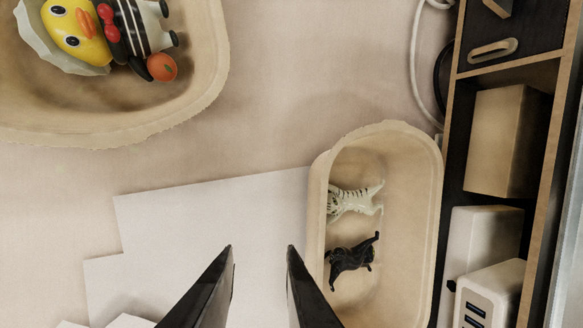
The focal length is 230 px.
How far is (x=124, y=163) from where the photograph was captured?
0.142 metres

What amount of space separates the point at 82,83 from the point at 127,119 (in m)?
0.044

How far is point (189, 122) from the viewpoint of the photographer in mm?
154

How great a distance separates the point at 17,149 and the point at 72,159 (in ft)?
0.074

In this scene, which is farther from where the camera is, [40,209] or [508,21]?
[508,21]

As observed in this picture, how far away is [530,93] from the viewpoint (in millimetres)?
181

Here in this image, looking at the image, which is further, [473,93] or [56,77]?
[473,93]

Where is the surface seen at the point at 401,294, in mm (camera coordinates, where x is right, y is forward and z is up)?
(99, 210, -117)

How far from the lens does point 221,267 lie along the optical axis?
0.086 metres

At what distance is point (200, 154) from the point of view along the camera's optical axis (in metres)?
0.159

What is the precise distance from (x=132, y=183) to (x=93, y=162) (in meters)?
0.023

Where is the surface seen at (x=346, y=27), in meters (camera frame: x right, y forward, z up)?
(0.046, 0.195, 0.115)

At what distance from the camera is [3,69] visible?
0.356ft

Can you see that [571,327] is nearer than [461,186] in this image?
Yes

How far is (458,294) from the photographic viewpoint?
0.184 metres

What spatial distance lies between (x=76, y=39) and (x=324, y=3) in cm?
16.4

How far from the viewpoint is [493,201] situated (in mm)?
233
